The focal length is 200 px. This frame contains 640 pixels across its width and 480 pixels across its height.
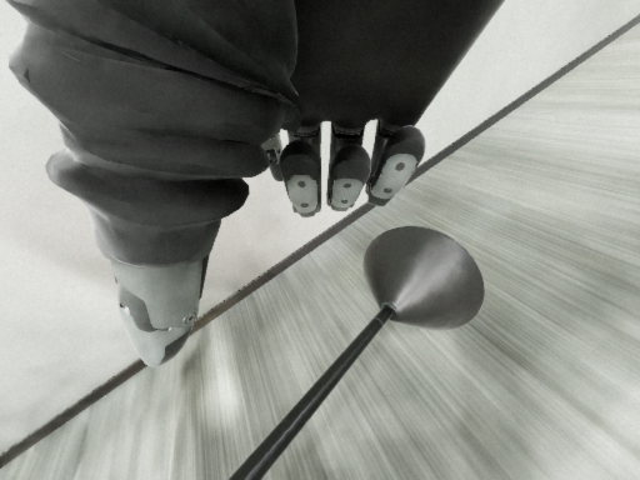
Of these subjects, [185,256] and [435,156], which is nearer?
[185,256]

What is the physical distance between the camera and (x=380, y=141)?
0.263 feet

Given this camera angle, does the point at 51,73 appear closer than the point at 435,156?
Yes

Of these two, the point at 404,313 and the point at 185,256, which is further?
the point at 404,313

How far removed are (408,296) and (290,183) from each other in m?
0.390

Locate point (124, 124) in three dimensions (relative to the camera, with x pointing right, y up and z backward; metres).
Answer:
(-0.017, 0.010, -0.018)

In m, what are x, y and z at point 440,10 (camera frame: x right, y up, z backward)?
(0.018, 0.035, -0.030)

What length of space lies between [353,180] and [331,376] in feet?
0.931

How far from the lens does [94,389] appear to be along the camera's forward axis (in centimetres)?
69.0

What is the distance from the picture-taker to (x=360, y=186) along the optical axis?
0.063 m

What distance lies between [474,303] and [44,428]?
1.342m

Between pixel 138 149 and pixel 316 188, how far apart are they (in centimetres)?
4.8

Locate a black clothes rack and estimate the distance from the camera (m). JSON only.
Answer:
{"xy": [405, 261], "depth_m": 0.416}

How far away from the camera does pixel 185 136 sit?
0.065 ft

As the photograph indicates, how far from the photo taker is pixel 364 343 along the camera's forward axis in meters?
0.316

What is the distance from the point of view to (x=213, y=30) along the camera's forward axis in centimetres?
1.8

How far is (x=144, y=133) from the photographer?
0.062 ft

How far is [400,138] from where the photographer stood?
0.053m
